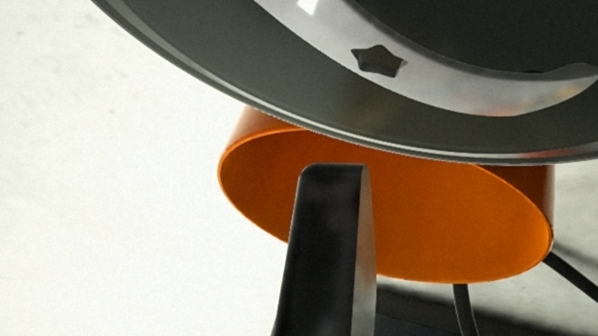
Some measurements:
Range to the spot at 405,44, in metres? 0.131
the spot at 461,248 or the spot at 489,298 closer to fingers spot at 461,248
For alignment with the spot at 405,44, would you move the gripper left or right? left
